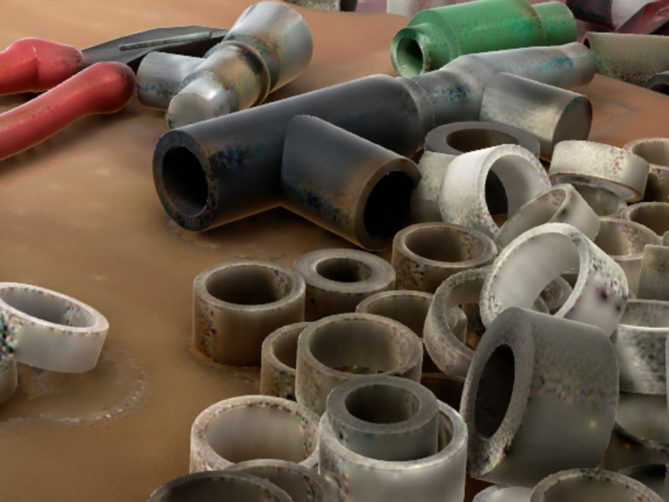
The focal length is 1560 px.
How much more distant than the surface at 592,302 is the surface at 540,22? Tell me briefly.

About 20.7 cm further away.

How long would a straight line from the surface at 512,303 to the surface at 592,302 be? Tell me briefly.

Looks like 2.5 cm.

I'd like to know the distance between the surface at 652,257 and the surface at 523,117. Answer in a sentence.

I get 11.1 cm.

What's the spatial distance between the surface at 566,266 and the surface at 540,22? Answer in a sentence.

They're about 20.1 cm apart.

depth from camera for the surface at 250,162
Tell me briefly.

Looks like 38.7 cm.

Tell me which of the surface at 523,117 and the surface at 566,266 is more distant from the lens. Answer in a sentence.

The surface at 523,117 is further away.

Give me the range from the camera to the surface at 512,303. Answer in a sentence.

Its depth is about 31.9 cm.

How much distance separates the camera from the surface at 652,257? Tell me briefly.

Maybe 33.8 cm.

